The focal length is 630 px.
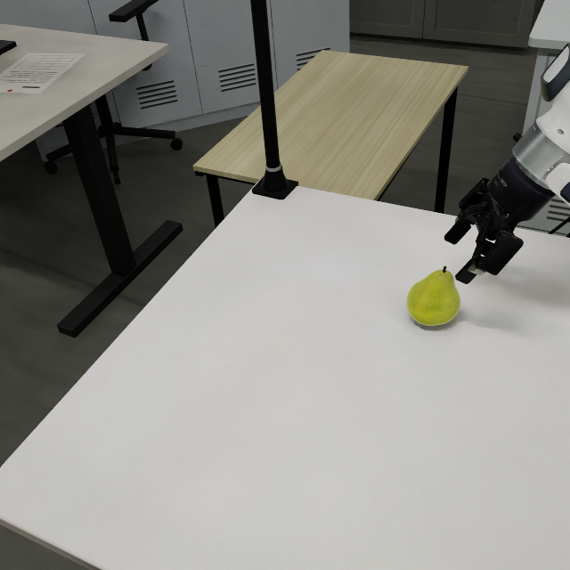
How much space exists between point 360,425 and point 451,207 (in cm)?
182.9

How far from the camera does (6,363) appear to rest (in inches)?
79.60

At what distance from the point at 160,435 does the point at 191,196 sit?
1.961 meters

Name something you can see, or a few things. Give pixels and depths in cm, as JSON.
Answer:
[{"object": "green pear", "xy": [435, 302], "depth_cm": 91.6}]

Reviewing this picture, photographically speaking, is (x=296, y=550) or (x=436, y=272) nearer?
(x=296, y=550)

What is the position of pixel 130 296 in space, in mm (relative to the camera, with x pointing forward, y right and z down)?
(2230, -547, 39)

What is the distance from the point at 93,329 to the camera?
6.938 ft

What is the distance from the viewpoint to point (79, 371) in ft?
6.470

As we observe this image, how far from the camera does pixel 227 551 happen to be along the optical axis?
0.710 meters

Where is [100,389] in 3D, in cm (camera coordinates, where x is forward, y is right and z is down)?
(90.6, -26.6, 15.1)

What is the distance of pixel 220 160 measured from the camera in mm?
1501

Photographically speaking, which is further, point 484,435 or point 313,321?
point 313,321

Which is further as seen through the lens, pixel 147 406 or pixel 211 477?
pixel 147 406

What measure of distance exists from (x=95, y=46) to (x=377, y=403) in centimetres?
171.2

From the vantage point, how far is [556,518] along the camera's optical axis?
28.00 inches

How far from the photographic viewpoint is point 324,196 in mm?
1243

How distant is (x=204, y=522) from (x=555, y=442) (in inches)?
17.42

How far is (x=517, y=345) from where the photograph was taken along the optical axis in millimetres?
912
